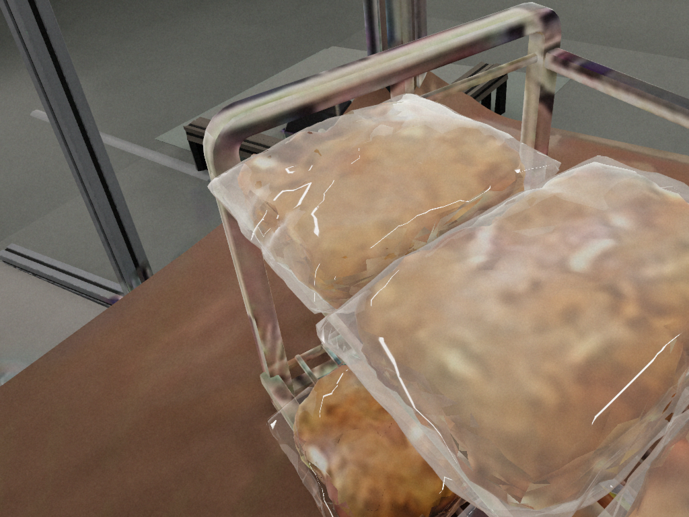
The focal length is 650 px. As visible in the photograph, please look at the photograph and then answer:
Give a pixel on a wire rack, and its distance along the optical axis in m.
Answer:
(600,77), 0.303 m

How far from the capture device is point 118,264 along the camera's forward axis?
1.087 metres

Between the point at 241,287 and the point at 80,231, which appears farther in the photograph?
the point at 80,231

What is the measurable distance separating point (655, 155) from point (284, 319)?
0.333 metres

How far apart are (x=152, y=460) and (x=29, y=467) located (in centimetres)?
6.9

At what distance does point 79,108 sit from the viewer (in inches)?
36.23

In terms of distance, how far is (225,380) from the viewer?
38.9 centimetres

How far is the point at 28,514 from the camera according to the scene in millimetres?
334

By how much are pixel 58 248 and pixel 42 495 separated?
1591 millimetres

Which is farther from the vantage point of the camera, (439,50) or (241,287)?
(241,287)

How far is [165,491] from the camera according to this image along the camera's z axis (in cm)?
33.6

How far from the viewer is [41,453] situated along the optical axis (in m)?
0.362

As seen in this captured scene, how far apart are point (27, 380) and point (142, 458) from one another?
0.108m

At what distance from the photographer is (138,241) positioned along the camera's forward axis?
1085mm

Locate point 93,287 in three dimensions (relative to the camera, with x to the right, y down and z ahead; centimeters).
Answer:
(-54.7, 6.2, 141.5)

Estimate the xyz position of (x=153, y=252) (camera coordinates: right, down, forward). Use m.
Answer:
(-0.509, -0.015, 1.734)

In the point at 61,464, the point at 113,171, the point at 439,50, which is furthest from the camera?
the point at 113,171

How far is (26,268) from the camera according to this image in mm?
1508
